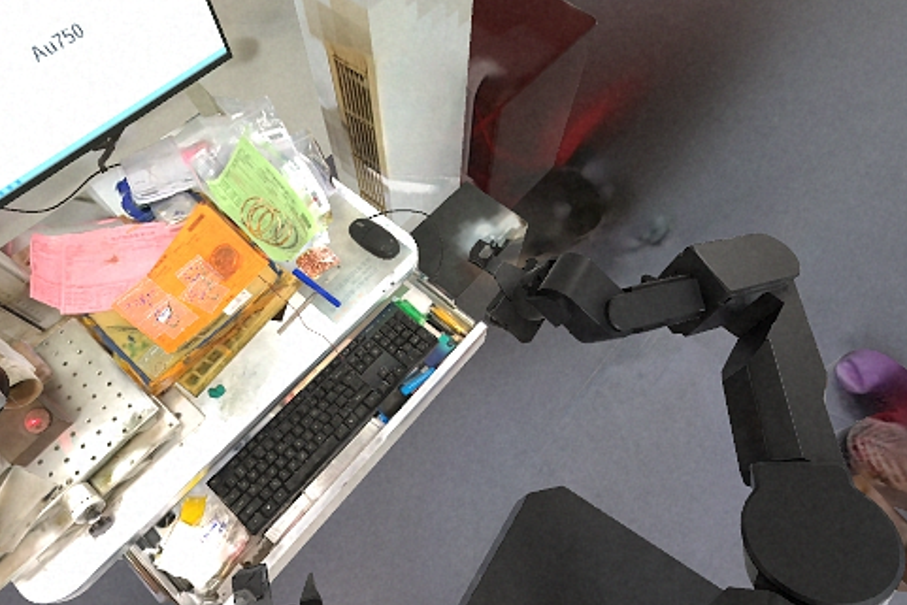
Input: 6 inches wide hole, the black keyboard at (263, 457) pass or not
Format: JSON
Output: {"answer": true}
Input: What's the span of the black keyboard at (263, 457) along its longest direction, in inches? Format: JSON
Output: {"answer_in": 17.1}
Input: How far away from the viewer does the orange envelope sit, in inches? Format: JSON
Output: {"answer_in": 34.3}
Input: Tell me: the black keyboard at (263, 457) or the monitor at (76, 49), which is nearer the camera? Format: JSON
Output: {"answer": "monitor"}
